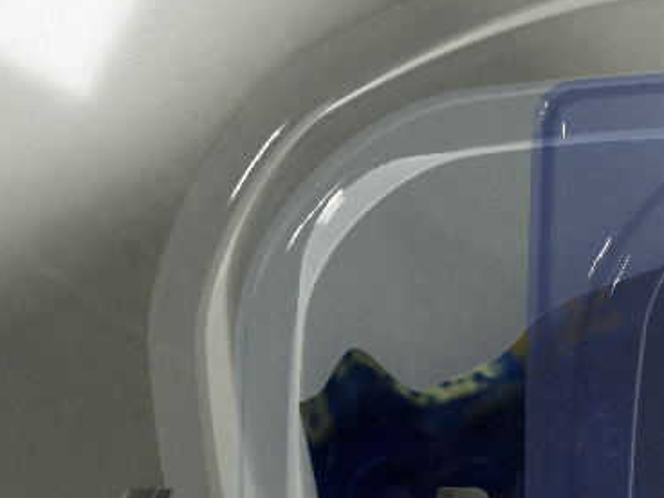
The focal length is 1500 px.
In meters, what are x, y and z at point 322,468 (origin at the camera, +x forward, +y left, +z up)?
(0.249, 0.002, -0.036)

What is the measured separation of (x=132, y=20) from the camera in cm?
25.7

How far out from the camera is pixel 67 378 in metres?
0.266

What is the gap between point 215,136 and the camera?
26.2 centimetres

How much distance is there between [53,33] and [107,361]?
58mm

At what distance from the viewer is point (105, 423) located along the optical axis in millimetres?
268

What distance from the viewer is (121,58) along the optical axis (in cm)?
25.8

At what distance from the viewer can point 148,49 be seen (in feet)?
0.848

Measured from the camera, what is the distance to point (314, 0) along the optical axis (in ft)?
0.856

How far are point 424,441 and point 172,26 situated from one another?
3.29 inches

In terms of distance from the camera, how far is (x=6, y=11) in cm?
25.4

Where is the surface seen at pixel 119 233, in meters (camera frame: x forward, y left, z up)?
(0.263, 0.037, 0.003)

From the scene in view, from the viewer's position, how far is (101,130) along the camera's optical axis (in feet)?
0.852

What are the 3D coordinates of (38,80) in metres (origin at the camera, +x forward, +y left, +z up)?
(0.257, 0.050, 0.029)
